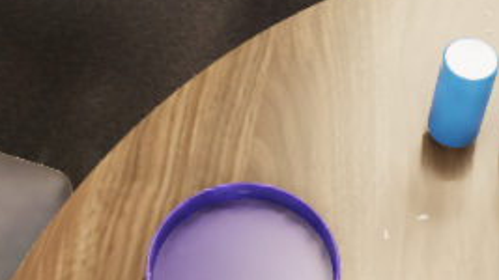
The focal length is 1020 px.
(1) Width of the blue cylinder seen at x=453, y=96 please. Use centimetres. Round it.
Solution: The estimated width of the blue cylinder seen at x=453, y=96 is 3 centimetres.
(2) What's the distance between the purple lid seen at x=262, y=273 and the blue cylinder seen at x=453, y=96? Use centimetres. Round it.
Solution: distance from the purple lid seen at x=262, y=273 to the blue cylinder seen at x=453, y=96 is roughly 13 centimetres
